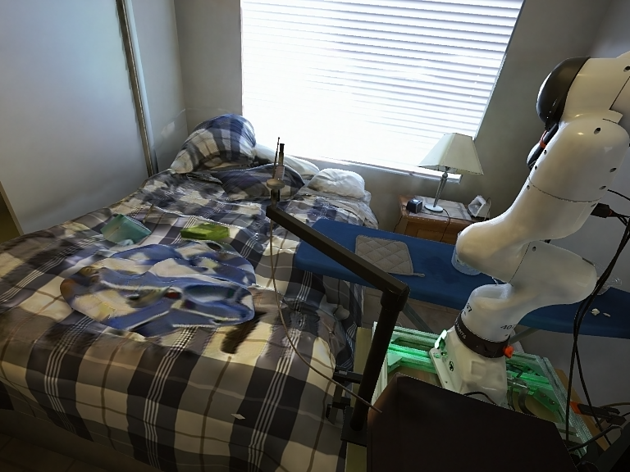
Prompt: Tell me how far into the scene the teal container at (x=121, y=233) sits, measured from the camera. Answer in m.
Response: The depth is 1.28 metres.

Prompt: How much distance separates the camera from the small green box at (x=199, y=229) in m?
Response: It's roughly 1.32 metres from the lens.

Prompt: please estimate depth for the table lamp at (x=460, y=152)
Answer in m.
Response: 1.86 metres.

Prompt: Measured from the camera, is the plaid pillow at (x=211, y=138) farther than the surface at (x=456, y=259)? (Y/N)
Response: Y

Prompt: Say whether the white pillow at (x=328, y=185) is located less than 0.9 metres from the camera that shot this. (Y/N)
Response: N

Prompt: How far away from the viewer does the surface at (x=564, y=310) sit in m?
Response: Depth: 0.97 metres.

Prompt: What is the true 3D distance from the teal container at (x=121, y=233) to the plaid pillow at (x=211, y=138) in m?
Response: Somewhere around 1.06 metres.

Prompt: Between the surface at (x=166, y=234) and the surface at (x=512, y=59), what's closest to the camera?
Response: The surface at (x=166, y=234) is the nearer one.

